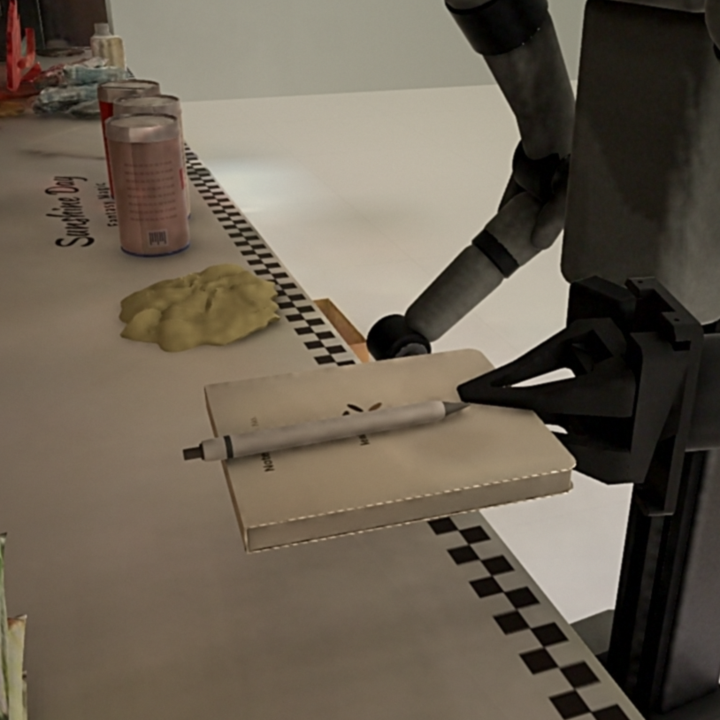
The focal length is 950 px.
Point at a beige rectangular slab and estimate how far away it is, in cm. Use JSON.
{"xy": [428, 486], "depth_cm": 38.3}
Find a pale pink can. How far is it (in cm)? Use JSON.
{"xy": [153, 231], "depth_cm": 87.4}
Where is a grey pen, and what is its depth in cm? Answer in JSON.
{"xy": [244, 445], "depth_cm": 39.9}
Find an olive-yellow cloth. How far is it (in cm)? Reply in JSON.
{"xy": [213, 314], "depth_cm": 74.9}
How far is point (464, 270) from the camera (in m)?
1.123
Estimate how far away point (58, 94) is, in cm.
140.4
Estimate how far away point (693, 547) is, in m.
1.083
